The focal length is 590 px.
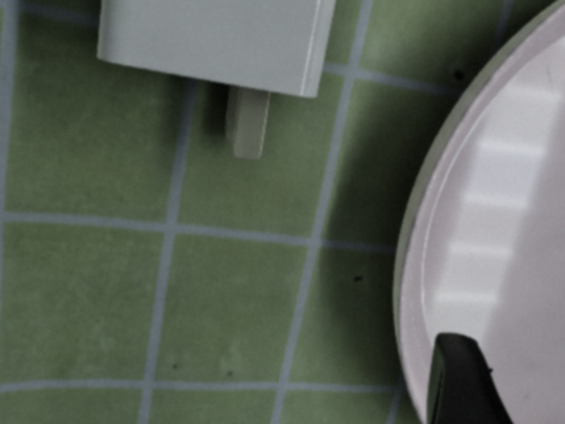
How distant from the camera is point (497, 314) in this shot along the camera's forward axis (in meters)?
0.18

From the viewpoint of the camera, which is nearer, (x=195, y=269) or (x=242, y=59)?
(x=242, y=59)

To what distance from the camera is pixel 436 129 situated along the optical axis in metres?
0.16

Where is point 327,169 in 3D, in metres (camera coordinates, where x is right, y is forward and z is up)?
(0.012, 0.158, 0.012)

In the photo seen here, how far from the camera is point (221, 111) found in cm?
14.8

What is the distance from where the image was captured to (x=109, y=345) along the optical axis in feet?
0.53

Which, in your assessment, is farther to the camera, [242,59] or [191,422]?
[191,422]

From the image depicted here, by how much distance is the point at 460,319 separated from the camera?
181 mm

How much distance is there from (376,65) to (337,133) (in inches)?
0.80

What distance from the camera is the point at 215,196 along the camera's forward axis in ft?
0.51

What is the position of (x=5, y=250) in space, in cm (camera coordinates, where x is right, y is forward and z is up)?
(-6.6, 14.5, -0.9)

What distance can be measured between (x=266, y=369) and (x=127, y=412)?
41 mm

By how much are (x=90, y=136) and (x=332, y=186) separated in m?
0.06

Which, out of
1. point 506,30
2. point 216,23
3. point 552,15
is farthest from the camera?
point 506,30

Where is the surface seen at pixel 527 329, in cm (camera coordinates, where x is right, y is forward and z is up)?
(8.1, 18.9, -3.9)

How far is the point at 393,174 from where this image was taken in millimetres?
164

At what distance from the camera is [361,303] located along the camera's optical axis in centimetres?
17.6

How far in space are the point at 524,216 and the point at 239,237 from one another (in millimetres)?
86

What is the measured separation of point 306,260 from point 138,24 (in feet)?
0.26

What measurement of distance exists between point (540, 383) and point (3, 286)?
17.0cm

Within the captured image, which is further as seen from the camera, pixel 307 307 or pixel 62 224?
pixel 307 307

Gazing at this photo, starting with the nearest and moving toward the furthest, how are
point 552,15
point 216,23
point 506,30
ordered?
point 216,23
point 552,15
point 506,30

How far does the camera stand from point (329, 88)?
152mm
